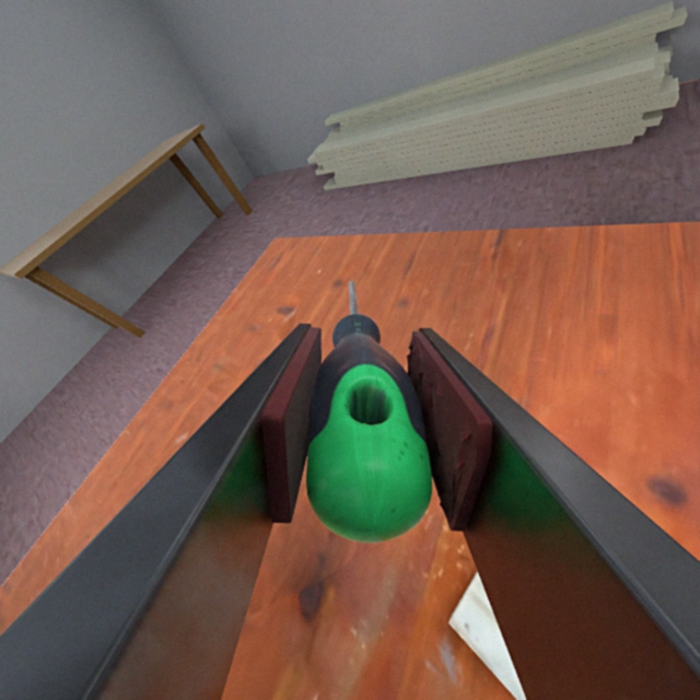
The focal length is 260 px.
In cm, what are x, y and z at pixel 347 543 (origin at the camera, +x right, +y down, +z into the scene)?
(-0.3, 20.5, 28.1)

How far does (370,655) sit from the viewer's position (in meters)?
0.230

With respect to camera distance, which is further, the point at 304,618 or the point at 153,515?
the point at 304,618

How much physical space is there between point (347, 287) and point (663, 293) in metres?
0.420

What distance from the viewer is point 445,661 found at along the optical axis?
0.213 metres

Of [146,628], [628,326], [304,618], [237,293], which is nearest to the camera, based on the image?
[146,628]

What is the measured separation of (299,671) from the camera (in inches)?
9.49

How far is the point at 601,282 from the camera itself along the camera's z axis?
0.334m

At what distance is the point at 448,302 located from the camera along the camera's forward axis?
0.401 m

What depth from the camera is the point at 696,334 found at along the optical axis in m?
0.270

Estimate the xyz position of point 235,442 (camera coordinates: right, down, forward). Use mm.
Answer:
(-13, 10, 29)

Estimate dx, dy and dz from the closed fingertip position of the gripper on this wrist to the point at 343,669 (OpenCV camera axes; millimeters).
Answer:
(-9, 276, 153)

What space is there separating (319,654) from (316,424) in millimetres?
327

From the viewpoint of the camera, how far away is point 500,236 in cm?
43.5

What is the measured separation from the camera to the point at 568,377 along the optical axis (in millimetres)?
290

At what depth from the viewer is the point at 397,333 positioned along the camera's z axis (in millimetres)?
405

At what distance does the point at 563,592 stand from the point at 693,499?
1.098ft

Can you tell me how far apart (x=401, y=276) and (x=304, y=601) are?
455 millimetres

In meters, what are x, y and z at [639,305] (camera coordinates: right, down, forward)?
(0.332, -0.051, 0.304)

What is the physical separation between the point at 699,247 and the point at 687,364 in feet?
0.555

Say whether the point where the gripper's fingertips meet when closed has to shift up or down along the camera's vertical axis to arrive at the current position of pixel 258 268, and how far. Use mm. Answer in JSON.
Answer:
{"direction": "up", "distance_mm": 209}

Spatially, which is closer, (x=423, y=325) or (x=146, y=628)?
(x=146, y=628)

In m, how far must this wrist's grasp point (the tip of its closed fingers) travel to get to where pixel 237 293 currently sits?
0.637

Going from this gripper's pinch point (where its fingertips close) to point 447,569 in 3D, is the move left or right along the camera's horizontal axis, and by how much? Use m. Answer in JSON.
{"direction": "right", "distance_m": 0.086}

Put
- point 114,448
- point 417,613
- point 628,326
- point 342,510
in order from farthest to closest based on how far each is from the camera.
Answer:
point 114,448, point 628,326, point 417,613, point 342,510

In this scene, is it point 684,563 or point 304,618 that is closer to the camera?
point 684,563
